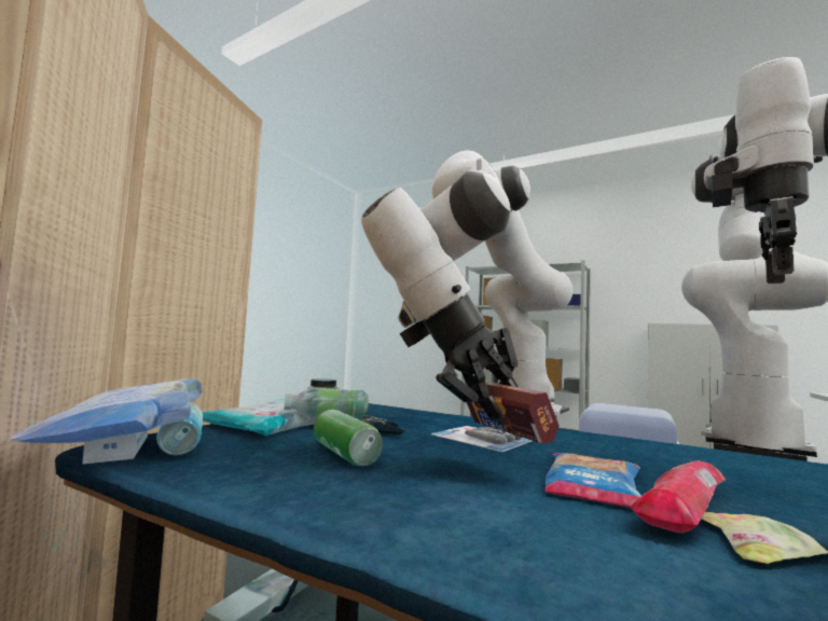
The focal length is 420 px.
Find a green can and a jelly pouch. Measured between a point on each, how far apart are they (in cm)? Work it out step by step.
Green can: at (335, 427), depth ≈ 61.9 cm
Jelly pouch: at (771, 540), depth ≈ 37.6 cm
Gap in the image plane ≈ 44.0 cm
Depth gap = 61.9 - 37.6 = 24.3 cm
Total distance = √(gap in the image plane² + depth gap²) = √(44.0² + 24.3²) = 50.3 cm
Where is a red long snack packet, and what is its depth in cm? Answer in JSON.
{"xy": [674, 496], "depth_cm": 41.4}
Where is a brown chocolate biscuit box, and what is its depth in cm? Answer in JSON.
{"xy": [516, 409], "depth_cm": 53.9}
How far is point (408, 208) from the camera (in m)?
0.56
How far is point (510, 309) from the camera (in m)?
1.17
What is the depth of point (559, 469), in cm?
56.3
